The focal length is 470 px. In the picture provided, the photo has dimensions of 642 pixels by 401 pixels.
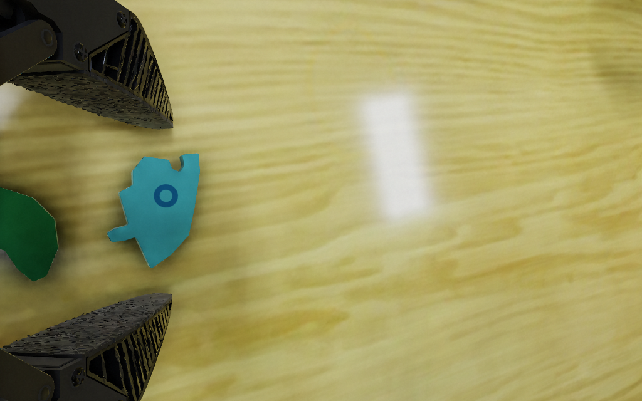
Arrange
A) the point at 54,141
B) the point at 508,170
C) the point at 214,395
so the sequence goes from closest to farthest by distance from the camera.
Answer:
the point at 54,141
the point at 214,395
the point at 508,170

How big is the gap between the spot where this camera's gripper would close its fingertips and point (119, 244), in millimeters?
26

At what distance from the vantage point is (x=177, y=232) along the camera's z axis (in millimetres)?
204

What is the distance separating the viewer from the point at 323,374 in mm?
244

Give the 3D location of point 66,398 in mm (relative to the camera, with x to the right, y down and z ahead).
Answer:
(-63, 49, 116)

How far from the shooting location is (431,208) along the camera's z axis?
0.278 meters

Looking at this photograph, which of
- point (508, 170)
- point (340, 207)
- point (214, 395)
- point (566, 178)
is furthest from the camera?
point (566, 178)

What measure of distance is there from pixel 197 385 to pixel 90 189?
3.91 inches

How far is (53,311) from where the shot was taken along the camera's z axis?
189mm

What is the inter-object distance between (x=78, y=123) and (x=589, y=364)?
1.192 ft

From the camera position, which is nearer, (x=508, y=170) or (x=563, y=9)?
(x=508, y=170)

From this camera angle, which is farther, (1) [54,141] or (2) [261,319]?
(2) [261,319]

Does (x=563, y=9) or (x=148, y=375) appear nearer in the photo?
(x=148, y=375)

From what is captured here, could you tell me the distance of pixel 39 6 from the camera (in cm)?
10.7

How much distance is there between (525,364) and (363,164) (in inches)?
7.06

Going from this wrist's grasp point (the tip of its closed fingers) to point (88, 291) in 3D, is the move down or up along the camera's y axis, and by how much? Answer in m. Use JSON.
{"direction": "down", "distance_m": 0.033}

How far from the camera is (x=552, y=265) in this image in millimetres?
326

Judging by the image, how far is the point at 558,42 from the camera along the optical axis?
333 millimetres

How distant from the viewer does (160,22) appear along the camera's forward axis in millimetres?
210

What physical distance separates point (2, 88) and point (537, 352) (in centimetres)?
33.5

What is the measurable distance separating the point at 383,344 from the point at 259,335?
0.242ft

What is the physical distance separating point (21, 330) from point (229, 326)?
83 mm

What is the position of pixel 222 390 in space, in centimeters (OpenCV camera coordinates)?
(-4.6, 8.9, 22.0)

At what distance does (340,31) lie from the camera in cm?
25.2

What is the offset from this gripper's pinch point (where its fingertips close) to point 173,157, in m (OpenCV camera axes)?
(-0.002, -0.024, 0.011)

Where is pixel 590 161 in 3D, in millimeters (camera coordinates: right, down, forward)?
(199, -28, 347)

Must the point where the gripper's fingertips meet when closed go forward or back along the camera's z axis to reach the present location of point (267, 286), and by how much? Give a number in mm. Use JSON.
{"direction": "forward", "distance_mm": 30}
